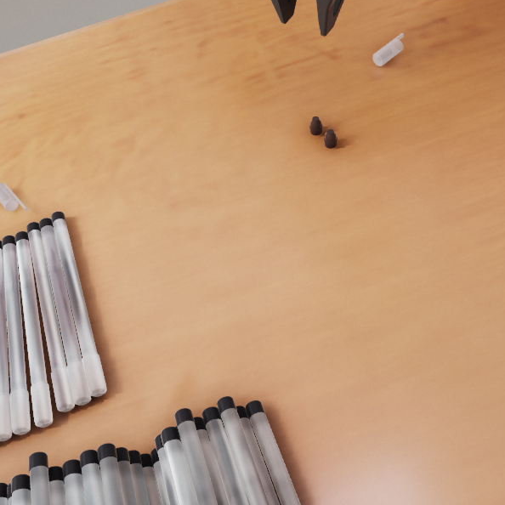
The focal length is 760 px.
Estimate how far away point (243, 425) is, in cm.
40.2
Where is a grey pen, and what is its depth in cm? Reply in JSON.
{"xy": [76, 494], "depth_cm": 36.8}
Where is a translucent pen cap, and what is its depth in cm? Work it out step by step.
Position in the image: (385, 57)
Edge pixels: (374, 62), (401, 42)
Span in pixels = sqrt((401 - 374)^2 + (62 - 42)^2) = 34 px
Real span: about 2.6 cm
Depth = focal length * real span / span in pixels = 760 * 2.6 / 34 = 58.1 cm
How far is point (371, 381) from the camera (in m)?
0.42
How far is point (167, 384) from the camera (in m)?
0.43
